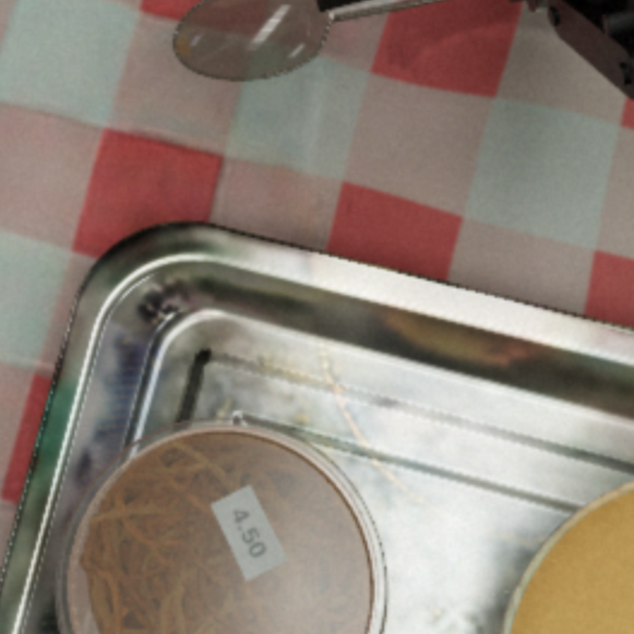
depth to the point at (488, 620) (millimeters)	433
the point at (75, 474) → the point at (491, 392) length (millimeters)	128
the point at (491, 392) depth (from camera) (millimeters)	440
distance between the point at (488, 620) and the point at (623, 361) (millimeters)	86
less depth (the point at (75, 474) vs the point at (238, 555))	point at (238, 555)
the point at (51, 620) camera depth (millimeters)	424
